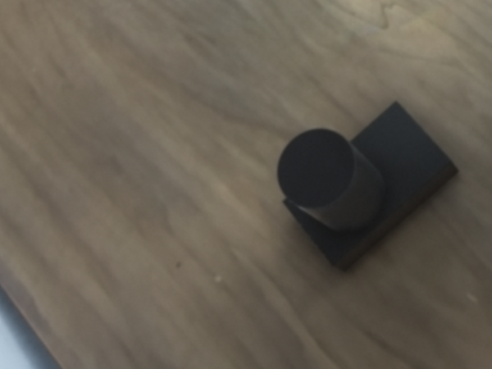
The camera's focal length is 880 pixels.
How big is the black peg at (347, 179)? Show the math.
True span ≈ 11.6 cm
Endpoints: (299, 222), (415, 120)
Span in the image = √((415 − 299)² + (222 − 120)²) = 154 px
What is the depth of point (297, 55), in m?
0.74
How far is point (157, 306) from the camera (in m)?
0.70
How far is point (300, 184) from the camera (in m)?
0.59
